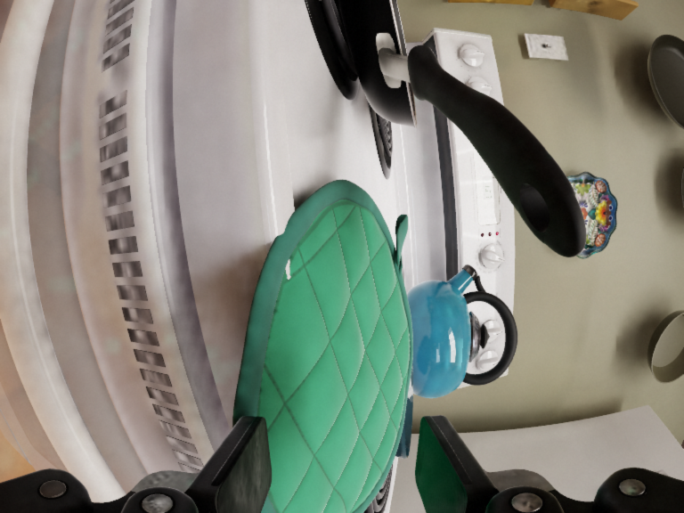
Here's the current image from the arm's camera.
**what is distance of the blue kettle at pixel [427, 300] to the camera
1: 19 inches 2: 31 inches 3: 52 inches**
1

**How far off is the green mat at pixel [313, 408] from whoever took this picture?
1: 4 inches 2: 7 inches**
1

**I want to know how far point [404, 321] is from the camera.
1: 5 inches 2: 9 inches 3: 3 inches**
2

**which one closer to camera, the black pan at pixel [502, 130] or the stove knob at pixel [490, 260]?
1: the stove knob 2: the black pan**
2

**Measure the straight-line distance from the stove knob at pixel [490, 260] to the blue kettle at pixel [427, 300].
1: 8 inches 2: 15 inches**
1

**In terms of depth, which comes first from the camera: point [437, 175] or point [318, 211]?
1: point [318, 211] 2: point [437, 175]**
1

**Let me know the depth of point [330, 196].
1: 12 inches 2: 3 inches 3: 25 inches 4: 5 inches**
4

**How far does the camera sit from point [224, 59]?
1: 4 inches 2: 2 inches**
1

